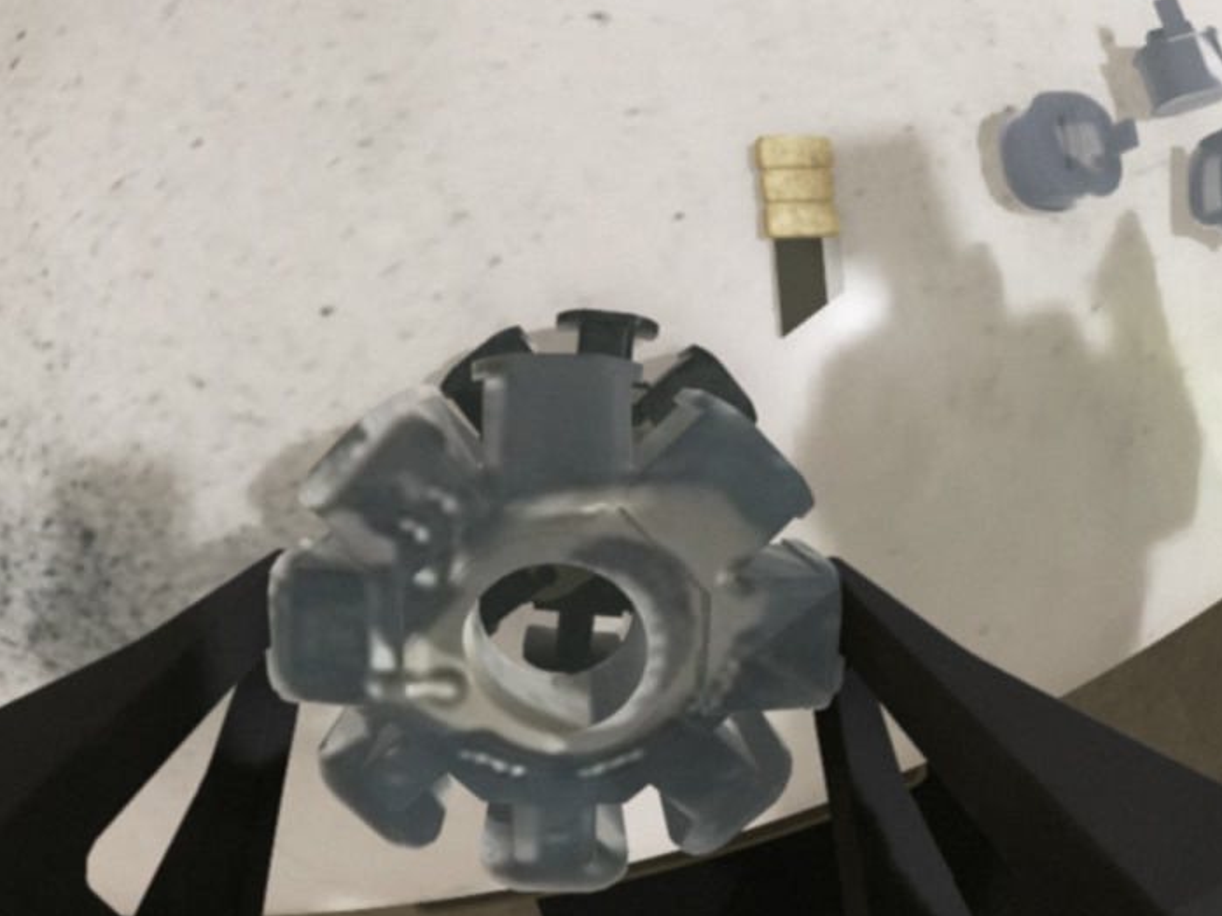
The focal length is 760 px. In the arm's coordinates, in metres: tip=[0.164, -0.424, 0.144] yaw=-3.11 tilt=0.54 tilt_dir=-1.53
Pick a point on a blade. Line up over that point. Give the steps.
Blade: pixel (792, 215)
Spot straight below the gripper: (564, 516)
Error right in the image ≈ 0.056 m
Error up in the image ≈ 0.073 m
Image right, in the arm's axes = (cos(yaw), sin(yaw)) = (cos(-3.11), sin(-3.11)) = (-1.000, -0.032)
Image up, in the arm's axes = (-sin(yaw), cos(yaw)) = (0.032, -1.000)
Move = error right * image right + error up * image up = 0.056 * (-1.000, -0.032) + 0.073 * (0.032, -1.000) = (-0.054, -0.075) m
New position = tip + move = (0.164, -0.424) + (-0.054, -0.075) = (0.110, -0.499) m
Length of the move = sqrt((-0.054)^2 + (-0.075)^2) = 0.092 m
Lined up before the move (within 0.02 m)? 0.092 >= 0.02, so no
